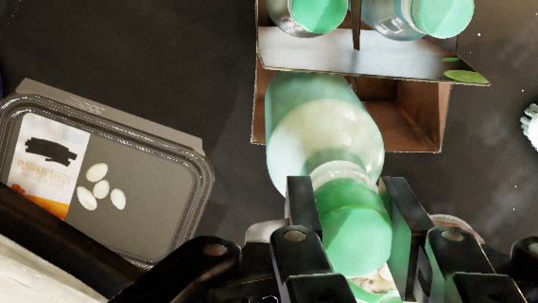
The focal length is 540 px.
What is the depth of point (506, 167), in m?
0.450
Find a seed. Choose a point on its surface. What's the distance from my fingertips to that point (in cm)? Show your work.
Where the fingertips would meet: pixel (344, 205), depth: about 17.2 cm
Seed: pixel (95, 173), depth: about 43.1 cm
Forward = object depth - fingertip depth = 43.1 - 17.2 = 25.9 cm
Right of the fingertips: about -16.9 cm
Down from the fingertips: about -0.8 cm
Straight-line distance = sqrt(forward^2 + right^2 + down^2) = sqrt(25.9^2 + (-16.9)^2 + (-0.8)^2) = 30.9 cm
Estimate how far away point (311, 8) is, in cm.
23.5
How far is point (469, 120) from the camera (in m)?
0.434
